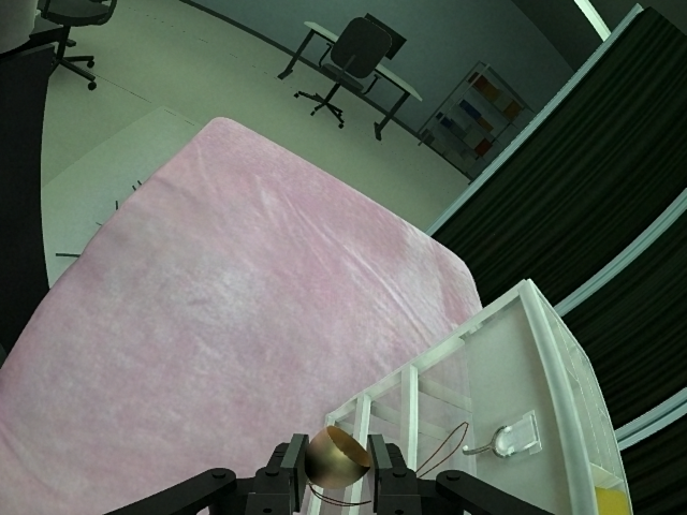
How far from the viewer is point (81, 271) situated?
0.845 ft

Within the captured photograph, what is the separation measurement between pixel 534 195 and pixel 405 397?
2.737 feet

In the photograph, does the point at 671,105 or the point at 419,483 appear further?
the point at 671,105

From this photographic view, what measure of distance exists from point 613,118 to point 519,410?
3.082 feet

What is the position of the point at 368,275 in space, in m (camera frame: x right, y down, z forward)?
(0.041, 0.029, 0.544)

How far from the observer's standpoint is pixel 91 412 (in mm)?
192

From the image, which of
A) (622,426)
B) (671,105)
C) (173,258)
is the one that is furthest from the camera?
(671,105)

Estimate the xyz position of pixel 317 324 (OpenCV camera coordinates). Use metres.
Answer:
(-0.033, 0.084, 0.408)

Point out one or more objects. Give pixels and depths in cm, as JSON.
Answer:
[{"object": "small gold bell", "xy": [323, 466], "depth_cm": 11.5}]

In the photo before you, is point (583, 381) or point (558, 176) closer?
point (583, 381)

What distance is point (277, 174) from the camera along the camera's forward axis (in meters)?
0.58

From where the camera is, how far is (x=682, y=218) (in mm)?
591

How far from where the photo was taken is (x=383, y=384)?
0.27 metres

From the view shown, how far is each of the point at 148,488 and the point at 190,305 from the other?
188 mm

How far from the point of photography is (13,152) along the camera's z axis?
203 millimetres

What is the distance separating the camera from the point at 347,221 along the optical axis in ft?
2.03

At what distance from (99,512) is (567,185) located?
1087mm

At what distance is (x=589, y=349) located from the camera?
70.5cm
